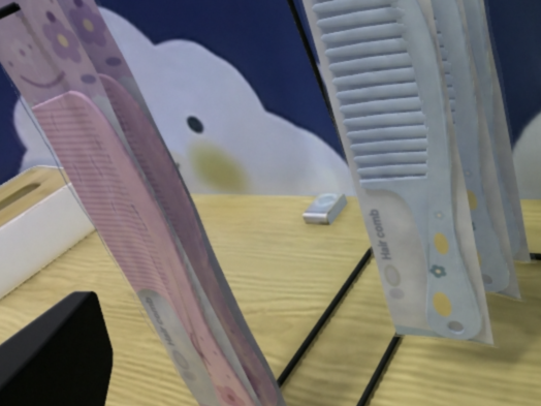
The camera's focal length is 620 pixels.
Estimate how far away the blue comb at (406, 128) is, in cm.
31.0
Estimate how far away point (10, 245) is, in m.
0.622
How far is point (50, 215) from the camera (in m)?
0.652
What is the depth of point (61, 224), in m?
0.664
